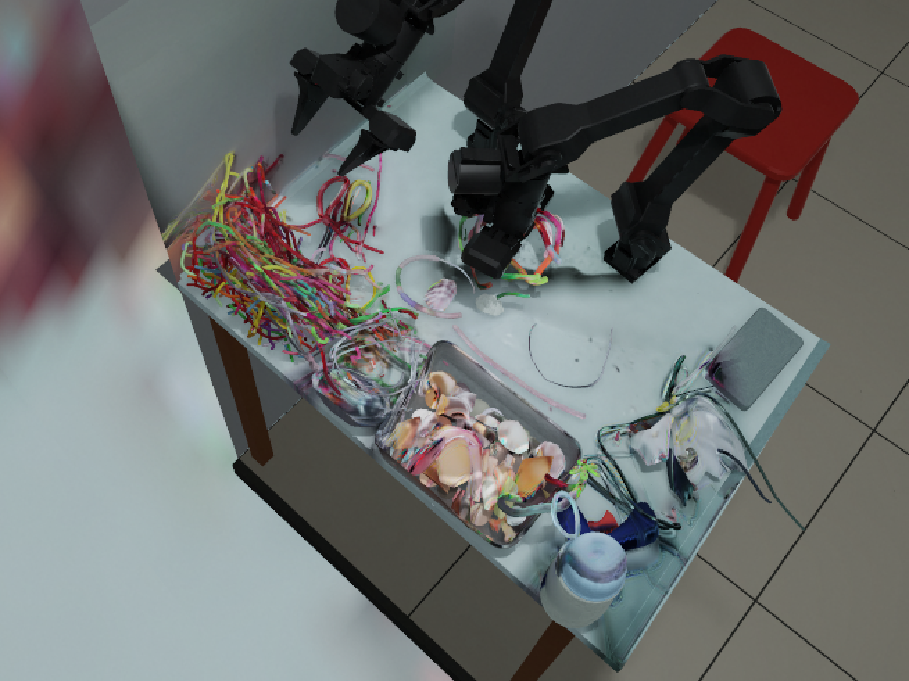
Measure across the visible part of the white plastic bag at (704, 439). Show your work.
Actual size ≈ 8.4 cm
Endpoints: (675, 454), (729, 427)
Size in the image = √((729 - 675)² + (454 - 427)²) = 60 px
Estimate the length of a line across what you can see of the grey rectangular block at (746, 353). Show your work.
Actual size ≈ 7.9 cm
Endpoints: (731, 339), (775, 378)
Size in the image = √((775 - 731)² + (378 - 339)²) = 59 px
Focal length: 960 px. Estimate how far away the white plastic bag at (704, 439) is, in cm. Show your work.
Distance = focal length · actual size / size in the image = 960 · 8.4 / 60 = 134.4 cm
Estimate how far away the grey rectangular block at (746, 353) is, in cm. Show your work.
Distance = focal length · actual size / size in the image = 960 · 7.9 / 59 = 128.5 cm
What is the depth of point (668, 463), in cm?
129.3
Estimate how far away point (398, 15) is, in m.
1.118
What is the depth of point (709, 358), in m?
1.382
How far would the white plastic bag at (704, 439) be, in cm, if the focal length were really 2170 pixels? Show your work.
Distance = focal length · actual size / size in the image = 2170 · 8.4 / 60 = 303.8 cm
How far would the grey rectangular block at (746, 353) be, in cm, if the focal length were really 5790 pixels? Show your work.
Distance = focal length · actual size / size in the image = 5790 · 7.9 / 59 = 775.3 cm
